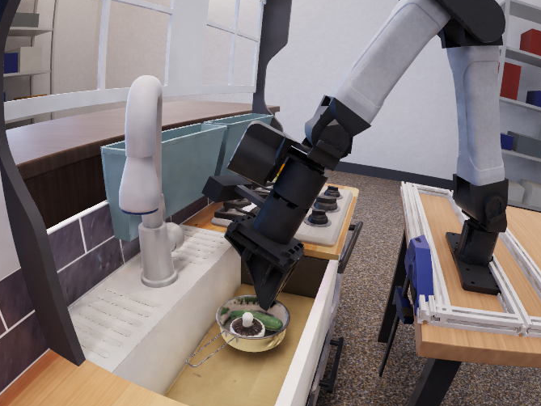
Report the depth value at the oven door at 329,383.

Approx. 721 millimetres

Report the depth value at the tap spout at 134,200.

Approx. 259 millimetres

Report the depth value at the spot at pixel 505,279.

Approx. 411 millimetres

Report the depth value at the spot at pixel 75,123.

Approx. 762 millimetres

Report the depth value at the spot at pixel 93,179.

Approx. 545 millimetres

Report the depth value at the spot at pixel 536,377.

Approx. 803 millimetres

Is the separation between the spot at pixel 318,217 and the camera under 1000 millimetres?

Yes

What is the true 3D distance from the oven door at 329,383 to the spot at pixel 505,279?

Approx. 488 millimetres

